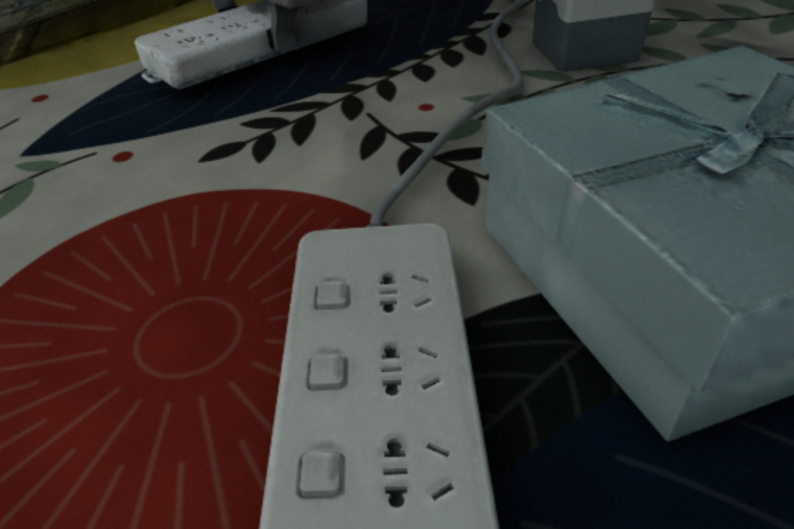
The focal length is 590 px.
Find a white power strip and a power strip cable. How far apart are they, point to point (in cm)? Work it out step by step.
White power strip: at (233, 36), depth ≈ 48.8 cm
Power strip cable: at (435, 143), depth ≈ 36.8 cm
Difference in the image plane ≈ 18.7 cm
Depth difference = 48.8 - 36.8 = 12.0 cm
Straight-line distance = √(difference in the image plane² + depth difference²) = √(18.7² + 12.0²) = 22.2 cm
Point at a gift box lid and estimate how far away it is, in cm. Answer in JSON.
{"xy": [697, 150], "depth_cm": 23.7}
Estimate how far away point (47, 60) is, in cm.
59.0
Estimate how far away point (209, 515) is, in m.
0.217
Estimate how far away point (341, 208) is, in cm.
35.6
